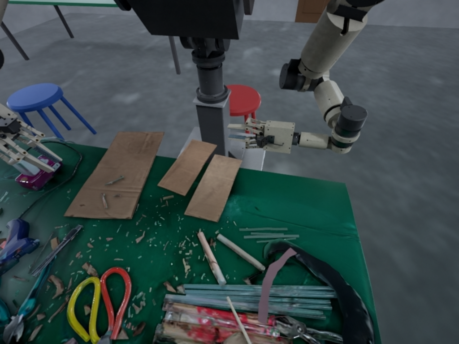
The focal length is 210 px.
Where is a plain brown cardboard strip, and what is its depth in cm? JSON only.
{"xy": [209, 196], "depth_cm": 57.2}
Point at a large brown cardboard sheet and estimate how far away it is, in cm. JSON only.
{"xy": [126, 148], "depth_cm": 71.1}
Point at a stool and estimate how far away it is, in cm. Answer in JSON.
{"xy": [29, 103], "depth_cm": 139.2}
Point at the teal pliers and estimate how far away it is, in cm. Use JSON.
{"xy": [15, 324], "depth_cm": 39.2}
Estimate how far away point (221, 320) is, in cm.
39.1
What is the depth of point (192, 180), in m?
0.613
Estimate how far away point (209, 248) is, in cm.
47.5
